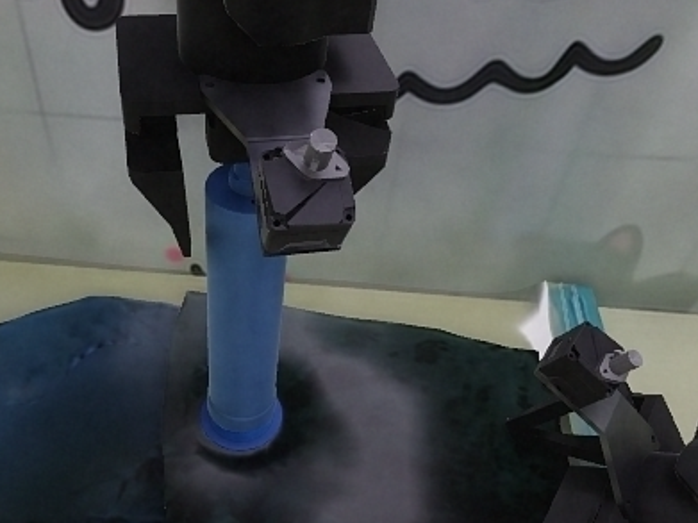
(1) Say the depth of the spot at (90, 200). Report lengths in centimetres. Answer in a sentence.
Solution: In camera coordinates, the spot at (90, 200) has a depth of 49.4 cm.
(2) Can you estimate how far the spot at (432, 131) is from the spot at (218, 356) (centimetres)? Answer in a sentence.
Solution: In the real scene, the spot at (218, 356) and the spot at (432, 131) are separated by 20.1 cm, point to point.
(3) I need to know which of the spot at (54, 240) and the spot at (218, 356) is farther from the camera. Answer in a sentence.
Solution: Comparing the spot at (54, 240) with the spot at (218, 356), the object at greater depth is the spot at (54, 240).
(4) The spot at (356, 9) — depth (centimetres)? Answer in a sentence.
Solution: The estimated depth of the spot at (356, 9) from the camera is 23.9 cm.
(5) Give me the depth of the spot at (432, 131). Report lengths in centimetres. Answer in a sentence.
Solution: The camera is separated from the spot at (432, 131) by 45.9 cm.
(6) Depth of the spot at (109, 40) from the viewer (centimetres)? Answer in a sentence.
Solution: The estimated depth of the spot at (109, 40) from the camera is 41.2 cm.
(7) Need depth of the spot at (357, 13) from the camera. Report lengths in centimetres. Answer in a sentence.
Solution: The estimated depth of the spot at (357, 13) from the camera is 24.1 cm.
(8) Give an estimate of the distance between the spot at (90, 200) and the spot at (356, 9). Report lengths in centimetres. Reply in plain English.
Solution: Straight-line distance, the spot at (90, 200) to the spot at (356, 9): 32.0 cm.
